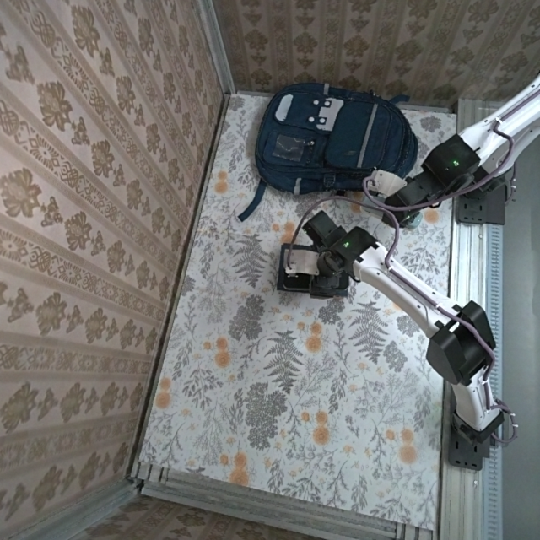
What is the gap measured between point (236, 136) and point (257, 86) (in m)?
0.216

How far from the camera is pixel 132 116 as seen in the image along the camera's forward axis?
73.7 cm

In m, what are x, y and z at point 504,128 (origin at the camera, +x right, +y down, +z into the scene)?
(0.398, -0.239, 0.628)

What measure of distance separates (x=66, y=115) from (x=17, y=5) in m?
0.139

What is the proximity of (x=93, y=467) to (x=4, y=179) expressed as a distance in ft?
2.033

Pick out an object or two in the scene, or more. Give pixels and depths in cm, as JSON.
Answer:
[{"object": "dark blue student bag", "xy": [317, 145], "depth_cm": 107.0}]

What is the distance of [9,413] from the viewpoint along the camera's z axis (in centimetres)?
53.2

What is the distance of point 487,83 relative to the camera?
3.488ft

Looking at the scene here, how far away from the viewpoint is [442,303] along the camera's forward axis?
1.856 feet

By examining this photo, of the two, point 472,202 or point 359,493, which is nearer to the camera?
point 359,493

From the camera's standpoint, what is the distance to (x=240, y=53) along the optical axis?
1.120 m

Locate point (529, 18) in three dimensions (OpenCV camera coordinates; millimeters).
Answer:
(612, -592, 874)

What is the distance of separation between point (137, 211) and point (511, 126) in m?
0.735

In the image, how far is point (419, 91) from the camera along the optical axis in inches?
44.75

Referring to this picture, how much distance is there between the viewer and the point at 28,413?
1.870 feet

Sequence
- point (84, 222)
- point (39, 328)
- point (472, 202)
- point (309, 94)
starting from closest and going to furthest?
1. point (39, 328)
2. point (84, 222)
3. point (472, 202)
4. point (309, 94)

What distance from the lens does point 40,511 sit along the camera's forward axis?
0.636 m

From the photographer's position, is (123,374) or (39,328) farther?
(123,374)
